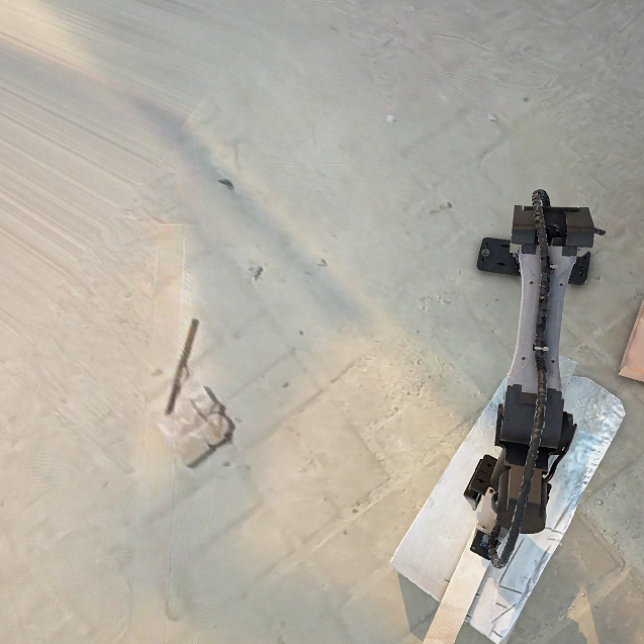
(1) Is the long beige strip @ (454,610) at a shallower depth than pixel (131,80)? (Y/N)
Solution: Y
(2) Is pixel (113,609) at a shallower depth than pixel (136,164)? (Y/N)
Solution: Y
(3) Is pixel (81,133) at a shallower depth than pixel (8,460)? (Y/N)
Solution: N
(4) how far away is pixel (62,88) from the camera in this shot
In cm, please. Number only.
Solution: 167
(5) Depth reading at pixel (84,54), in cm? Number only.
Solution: 171
